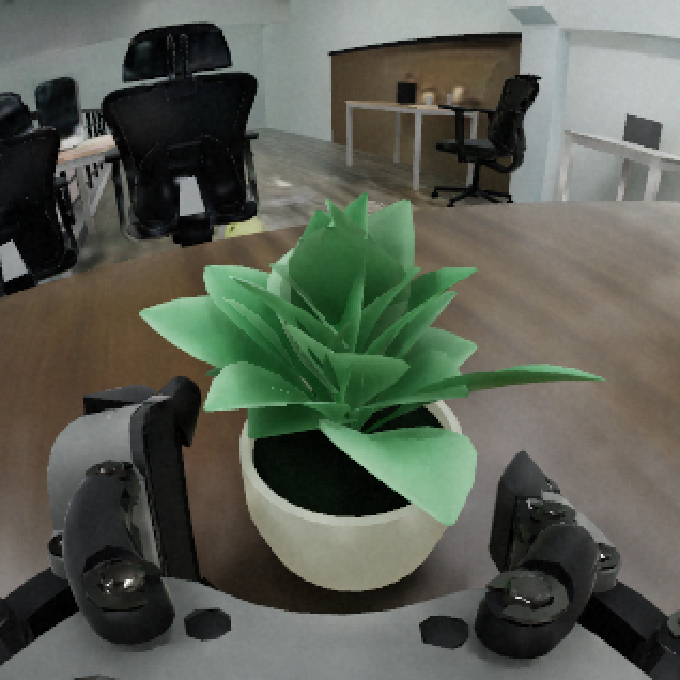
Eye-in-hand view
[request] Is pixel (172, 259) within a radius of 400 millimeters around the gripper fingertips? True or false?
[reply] True.
